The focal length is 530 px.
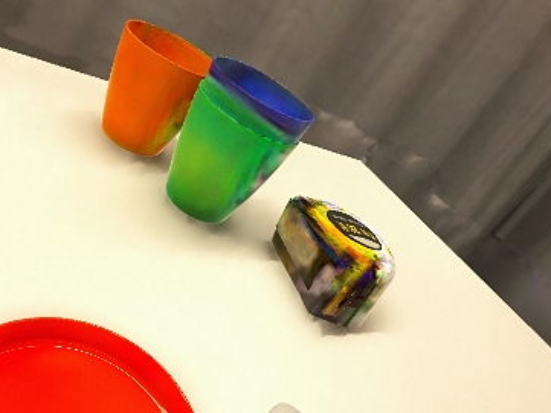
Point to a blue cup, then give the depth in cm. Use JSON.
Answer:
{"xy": [261, 116], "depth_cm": 31.3}

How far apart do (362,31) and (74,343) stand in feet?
3.013

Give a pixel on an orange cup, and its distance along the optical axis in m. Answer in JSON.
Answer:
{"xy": [165, 83], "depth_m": 0.349}

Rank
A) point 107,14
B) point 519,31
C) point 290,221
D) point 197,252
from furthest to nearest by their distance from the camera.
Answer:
point 519,31 → point 107,14 → point 290,221 → point 197,252

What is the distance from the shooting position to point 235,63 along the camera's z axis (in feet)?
1.193

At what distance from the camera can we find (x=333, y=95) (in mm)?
1085

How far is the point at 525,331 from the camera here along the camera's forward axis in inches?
21.55

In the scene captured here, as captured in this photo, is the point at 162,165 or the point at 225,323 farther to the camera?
the point at 162,165

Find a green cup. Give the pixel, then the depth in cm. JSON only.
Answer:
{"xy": [209, 174], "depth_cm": 33.5}

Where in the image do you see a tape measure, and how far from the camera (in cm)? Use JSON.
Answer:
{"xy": [342, 265], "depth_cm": 33.3}

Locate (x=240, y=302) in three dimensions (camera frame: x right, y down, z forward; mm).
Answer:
(-21, 56, 315)

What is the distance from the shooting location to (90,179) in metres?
0.329

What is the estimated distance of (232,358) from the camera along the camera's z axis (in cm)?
27.2

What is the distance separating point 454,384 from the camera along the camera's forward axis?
380mm

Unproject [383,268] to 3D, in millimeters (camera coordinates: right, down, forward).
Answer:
(69, 40, 353)

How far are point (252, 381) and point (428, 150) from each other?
3.934 ft

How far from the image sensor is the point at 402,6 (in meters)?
1.013

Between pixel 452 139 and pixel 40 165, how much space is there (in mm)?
1254

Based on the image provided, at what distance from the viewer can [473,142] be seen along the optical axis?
148.3cm

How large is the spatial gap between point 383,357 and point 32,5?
0.623 m

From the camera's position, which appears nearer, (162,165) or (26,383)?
(26,383)
